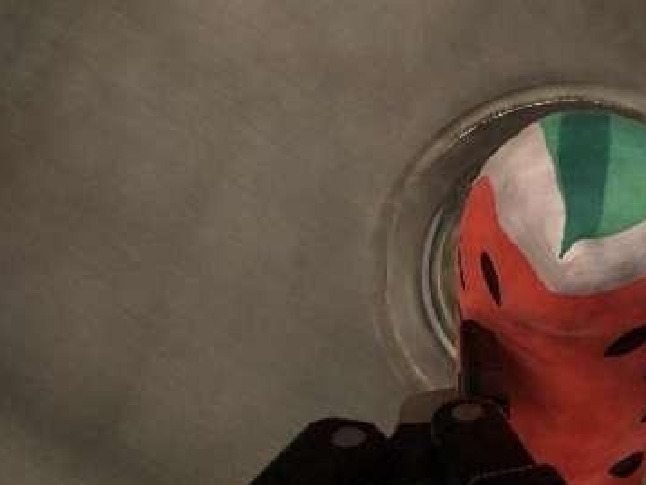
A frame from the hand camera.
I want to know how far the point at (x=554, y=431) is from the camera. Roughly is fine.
Estimated at 16 centimetres.
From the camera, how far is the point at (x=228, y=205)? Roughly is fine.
About 24 centimetres.
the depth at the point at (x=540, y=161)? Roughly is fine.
The depth is 12 centimetres.
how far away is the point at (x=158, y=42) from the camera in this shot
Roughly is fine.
22 centimetres, roughly.
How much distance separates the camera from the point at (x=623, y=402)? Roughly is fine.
Looks like 15 centimetres.
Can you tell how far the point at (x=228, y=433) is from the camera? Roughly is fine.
About 26 centimetres from the camera.
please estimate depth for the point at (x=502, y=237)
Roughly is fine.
Approximately 12 centimetres.
